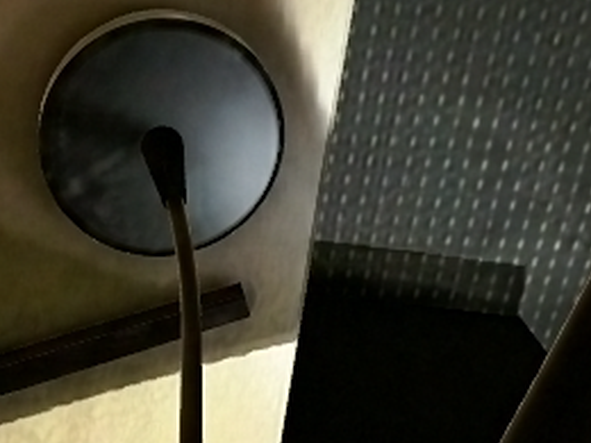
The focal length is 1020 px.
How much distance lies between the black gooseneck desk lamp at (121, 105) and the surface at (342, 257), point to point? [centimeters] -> 94.8 centimeters.
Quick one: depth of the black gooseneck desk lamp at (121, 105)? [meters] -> 0.483 meters.
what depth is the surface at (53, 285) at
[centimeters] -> 53.6 centimeters.
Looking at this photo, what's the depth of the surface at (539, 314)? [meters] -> 1.500 meters.
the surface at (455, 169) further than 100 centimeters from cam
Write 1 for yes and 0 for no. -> 1
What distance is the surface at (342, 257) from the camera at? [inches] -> 55.7 inches.
